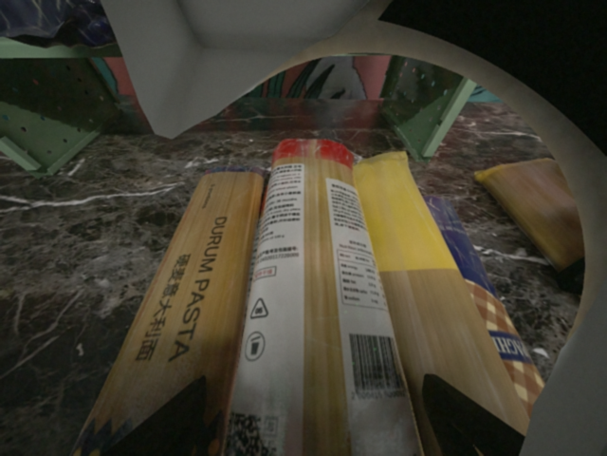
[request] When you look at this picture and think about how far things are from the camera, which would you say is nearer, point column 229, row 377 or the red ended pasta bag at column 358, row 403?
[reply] the red ended pasta bag at column 358, row 403
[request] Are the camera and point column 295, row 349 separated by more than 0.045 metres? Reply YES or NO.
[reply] YES
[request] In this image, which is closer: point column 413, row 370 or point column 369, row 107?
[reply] point column 413, row 370
